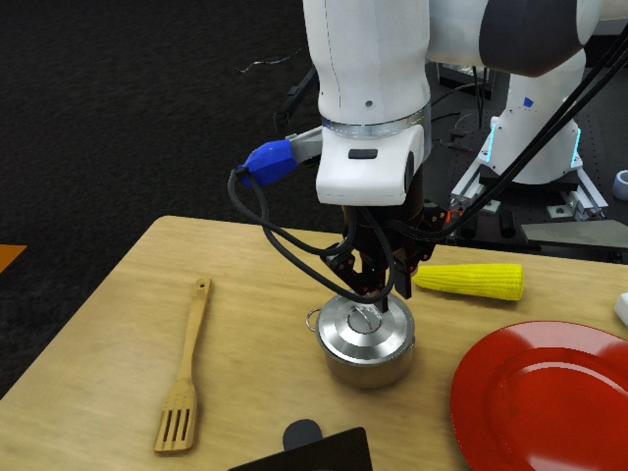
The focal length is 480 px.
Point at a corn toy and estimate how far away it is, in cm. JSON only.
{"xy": [438, 279], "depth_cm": 66.7}
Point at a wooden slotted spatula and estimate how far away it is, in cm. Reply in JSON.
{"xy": [184, 395], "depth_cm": 59.5}
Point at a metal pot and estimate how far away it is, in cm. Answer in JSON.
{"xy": [339, 365], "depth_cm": 56.8}
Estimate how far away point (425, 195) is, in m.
1.001
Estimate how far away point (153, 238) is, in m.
0.869
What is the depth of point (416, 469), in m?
0.506
